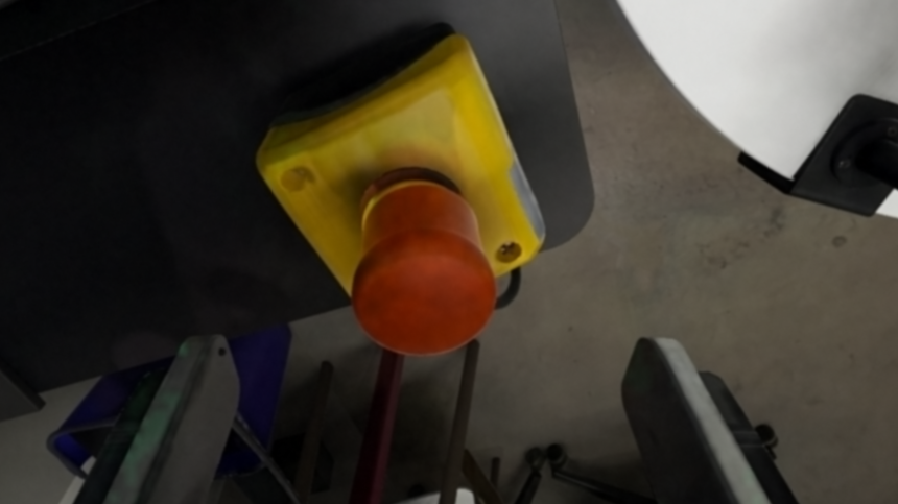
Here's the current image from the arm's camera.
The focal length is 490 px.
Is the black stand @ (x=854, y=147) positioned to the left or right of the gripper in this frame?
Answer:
right
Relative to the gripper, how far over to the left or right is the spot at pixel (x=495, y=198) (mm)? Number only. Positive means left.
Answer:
-23
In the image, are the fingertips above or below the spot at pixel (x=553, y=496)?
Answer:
above
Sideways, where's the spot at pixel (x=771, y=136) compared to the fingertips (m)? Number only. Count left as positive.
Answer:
-0.262
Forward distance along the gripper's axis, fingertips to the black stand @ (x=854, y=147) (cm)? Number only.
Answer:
23.6
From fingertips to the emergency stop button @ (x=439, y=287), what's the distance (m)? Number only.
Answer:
0.007
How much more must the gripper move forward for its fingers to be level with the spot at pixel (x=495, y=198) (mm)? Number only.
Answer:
52
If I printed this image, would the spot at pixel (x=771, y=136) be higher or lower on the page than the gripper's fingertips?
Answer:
higher
